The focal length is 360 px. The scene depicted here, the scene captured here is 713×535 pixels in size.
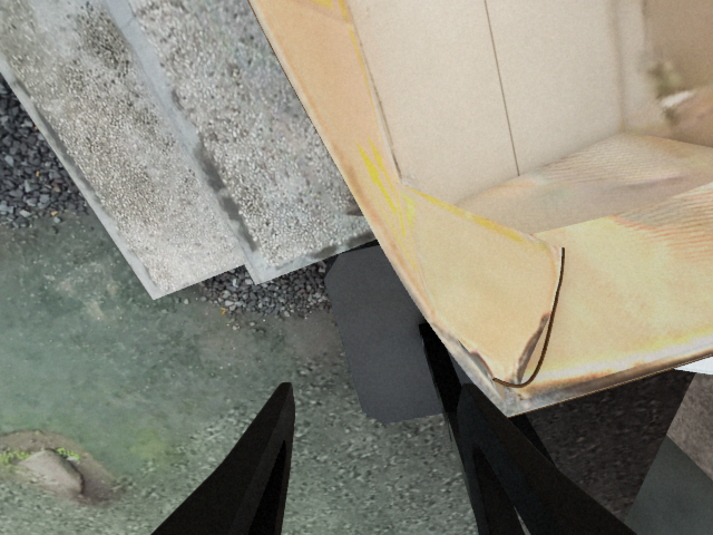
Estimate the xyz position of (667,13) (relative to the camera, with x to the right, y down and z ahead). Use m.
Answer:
(0.283, -0.231, 0.327)

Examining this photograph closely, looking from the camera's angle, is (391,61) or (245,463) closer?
(245,463)

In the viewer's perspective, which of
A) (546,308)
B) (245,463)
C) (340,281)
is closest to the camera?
(245,463)

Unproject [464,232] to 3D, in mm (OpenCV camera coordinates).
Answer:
(77, -25, 259)

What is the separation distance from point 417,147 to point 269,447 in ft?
1.287

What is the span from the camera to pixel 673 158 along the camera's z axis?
0.334 meters

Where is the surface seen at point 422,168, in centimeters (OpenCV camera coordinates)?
(7.8, -11.7, 42.5)

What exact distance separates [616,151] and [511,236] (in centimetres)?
23.0

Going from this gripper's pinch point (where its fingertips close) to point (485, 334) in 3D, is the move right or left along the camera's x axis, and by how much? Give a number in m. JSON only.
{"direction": "right", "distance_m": 0.067}

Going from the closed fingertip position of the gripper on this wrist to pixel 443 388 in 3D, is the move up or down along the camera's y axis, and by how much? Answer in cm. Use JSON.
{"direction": "down", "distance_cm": 22.4}

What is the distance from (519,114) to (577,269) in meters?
0.229

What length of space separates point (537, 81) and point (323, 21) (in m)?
0.291

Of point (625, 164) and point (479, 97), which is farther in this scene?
point (479, 97)

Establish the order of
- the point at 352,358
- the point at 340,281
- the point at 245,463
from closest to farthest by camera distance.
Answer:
1. the point at 245,463
2. the point at 340,281
3. the point at 352,358

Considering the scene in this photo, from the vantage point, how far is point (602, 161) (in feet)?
1.249

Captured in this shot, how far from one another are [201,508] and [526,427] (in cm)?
71.4

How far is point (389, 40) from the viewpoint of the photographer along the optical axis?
379 mm

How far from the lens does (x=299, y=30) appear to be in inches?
7.04

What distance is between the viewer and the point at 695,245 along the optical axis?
0.787 feet

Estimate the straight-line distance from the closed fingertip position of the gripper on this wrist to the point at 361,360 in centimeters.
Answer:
101.2

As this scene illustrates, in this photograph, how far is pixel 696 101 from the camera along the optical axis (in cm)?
32.6

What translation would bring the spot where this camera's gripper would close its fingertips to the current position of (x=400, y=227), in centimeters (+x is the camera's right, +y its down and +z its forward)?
(1.9, -6.1, 9.4)

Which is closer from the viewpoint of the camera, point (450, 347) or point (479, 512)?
point (479, 512)

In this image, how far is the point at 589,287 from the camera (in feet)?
0.794

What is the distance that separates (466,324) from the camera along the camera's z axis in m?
0.195

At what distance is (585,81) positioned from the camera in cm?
39.3

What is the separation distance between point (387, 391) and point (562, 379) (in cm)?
98.3
